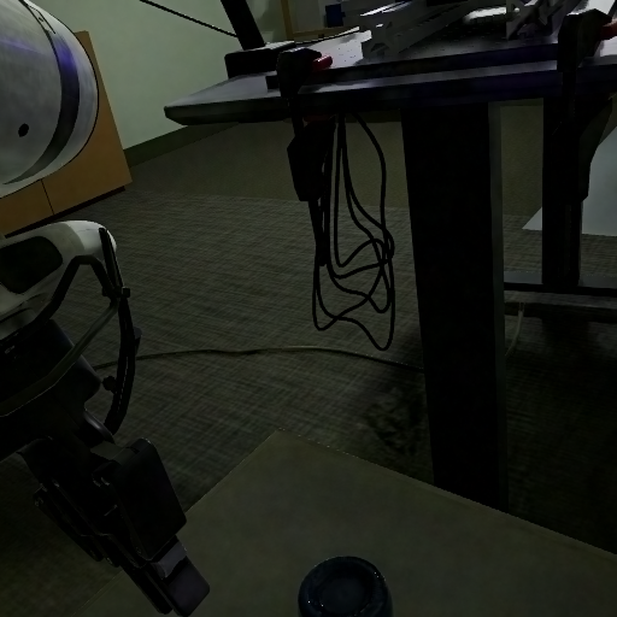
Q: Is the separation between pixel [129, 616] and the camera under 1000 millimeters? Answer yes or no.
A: yes
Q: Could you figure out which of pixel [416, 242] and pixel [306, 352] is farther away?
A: pixel [306, 352]
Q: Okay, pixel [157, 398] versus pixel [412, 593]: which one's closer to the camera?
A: pixel [412, 593]
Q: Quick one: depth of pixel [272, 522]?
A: 530 millimeters
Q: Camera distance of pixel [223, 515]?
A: 546 millimeters
